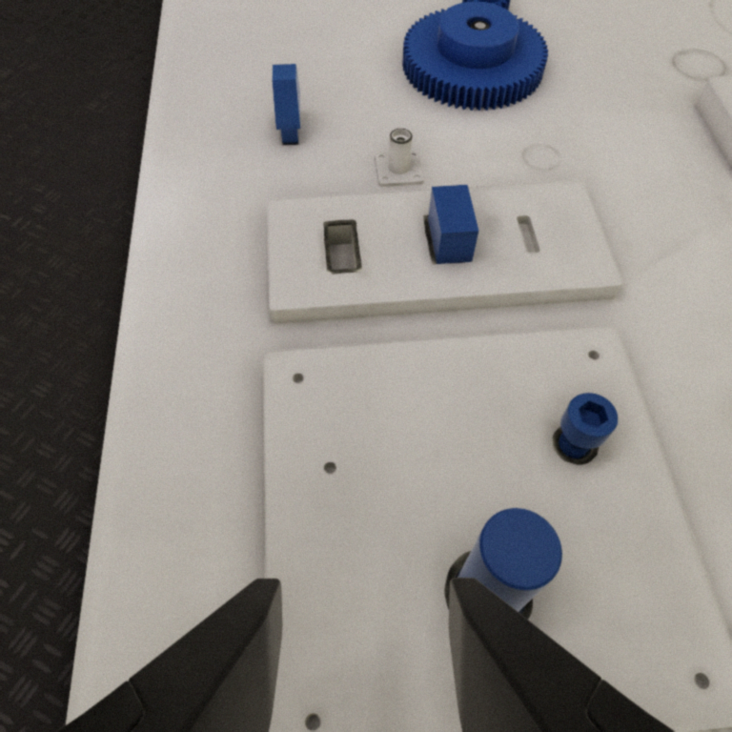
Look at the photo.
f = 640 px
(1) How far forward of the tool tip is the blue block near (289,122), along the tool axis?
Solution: 6 inches
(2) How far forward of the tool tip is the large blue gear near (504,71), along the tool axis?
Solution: 8 inches
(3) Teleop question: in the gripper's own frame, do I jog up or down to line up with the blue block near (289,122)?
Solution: up
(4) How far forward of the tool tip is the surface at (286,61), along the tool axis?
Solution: 8 inches
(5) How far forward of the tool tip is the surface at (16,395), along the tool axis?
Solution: 4 inches
